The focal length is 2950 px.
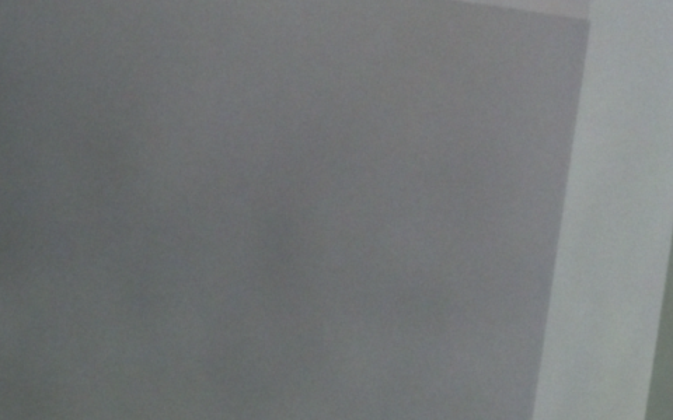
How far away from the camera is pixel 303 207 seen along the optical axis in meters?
3.976

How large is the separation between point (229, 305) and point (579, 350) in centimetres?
50.3

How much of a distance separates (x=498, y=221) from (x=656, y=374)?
30.6cm

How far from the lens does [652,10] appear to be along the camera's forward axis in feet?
13.689

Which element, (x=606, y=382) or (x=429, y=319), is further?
(x=606, y=382)

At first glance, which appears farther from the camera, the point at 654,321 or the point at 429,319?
the point at 654,321

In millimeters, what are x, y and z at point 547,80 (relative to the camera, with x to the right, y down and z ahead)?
(275, -169, 3857)

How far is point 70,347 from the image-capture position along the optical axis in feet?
13.524

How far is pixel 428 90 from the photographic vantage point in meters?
3.899

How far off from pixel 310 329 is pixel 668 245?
0.770 meters

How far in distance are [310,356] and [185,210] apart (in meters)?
0.263

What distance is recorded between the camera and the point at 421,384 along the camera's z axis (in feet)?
13.031

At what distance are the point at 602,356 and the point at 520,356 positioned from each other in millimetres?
373

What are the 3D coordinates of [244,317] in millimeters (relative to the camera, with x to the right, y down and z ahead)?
(-126, 147, 4032)

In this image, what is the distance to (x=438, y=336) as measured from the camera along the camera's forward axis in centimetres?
395.4

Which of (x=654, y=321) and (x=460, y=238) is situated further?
(x=654, y=321)

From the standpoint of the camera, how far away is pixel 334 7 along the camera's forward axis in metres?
3.911

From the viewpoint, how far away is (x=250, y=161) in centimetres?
398.6

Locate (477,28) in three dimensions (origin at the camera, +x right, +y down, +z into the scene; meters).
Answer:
(0.184, -0.238, 3.868)

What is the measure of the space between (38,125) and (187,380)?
1.341 feet

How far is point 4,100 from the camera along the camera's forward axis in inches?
160.15
